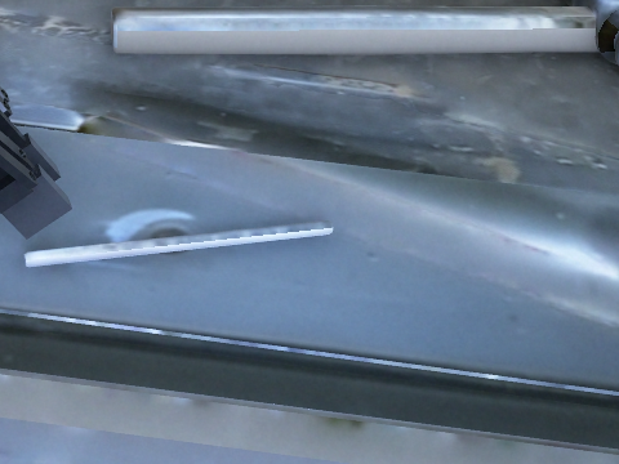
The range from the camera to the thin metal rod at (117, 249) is 44 centimetres.
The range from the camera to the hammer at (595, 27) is 61 centimetres.
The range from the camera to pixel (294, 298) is 44 centimetres.
